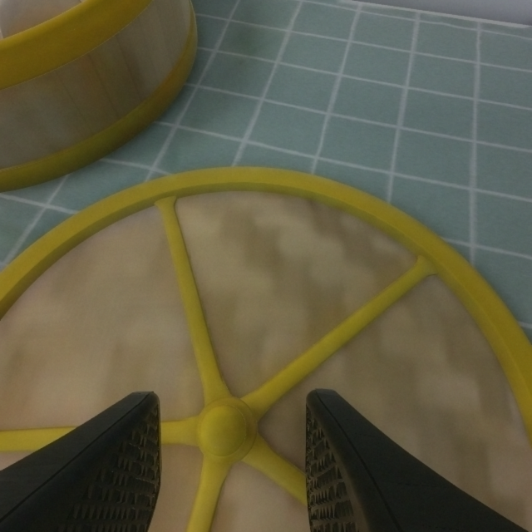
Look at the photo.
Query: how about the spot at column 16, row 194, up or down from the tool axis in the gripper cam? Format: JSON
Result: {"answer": "up"}
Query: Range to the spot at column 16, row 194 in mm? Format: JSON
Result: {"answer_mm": 194}
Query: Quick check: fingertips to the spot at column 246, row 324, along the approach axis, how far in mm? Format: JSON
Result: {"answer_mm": 52}
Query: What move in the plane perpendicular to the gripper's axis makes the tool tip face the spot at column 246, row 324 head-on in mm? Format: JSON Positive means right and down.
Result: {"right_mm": 1, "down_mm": -8}
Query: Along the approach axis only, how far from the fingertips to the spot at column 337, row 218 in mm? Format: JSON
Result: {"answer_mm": 98}
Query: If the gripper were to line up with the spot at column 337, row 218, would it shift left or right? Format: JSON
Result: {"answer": "right"}
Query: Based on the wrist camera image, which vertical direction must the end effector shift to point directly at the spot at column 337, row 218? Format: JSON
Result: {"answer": "up"}
